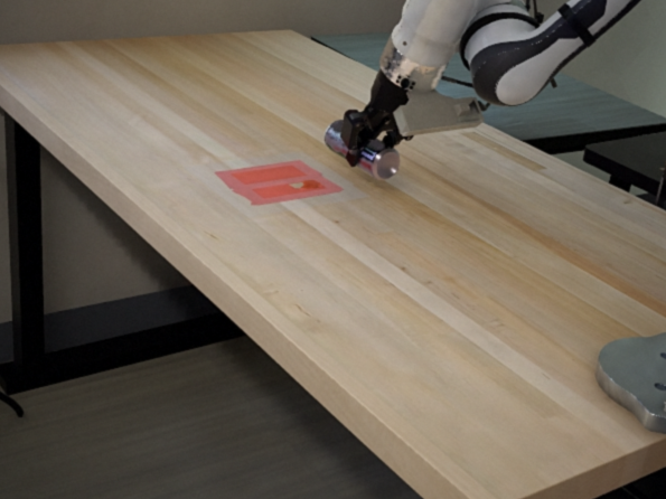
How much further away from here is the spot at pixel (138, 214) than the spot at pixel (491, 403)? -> 0.35 meters.
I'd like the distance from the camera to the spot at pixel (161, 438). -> 2.12 meters.
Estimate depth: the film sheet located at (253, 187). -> 1.48 meters.
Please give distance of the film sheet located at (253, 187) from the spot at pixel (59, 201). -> 0.88 meters.
